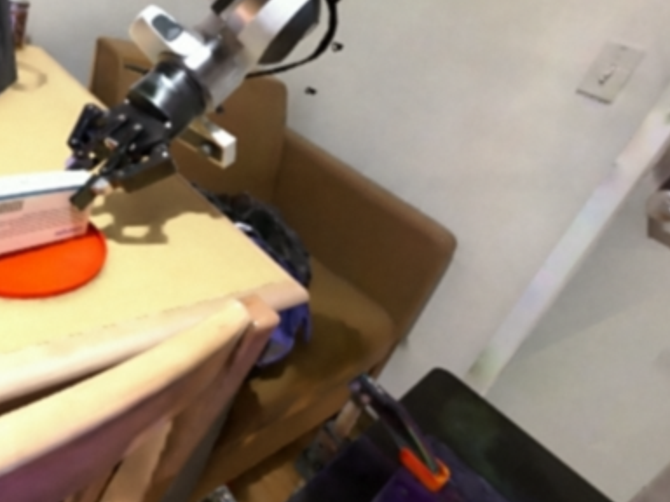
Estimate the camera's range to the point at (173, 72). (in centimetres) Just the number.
46.9
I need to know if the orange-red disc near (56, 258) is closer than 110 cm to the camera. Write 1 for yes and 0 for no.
1
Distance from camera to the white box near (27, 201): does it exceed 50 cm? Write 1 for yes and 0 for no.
0
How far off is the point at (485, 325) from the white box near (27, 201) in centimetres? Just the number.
110.8
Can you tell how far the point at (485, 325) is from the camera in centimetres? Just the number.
128.8
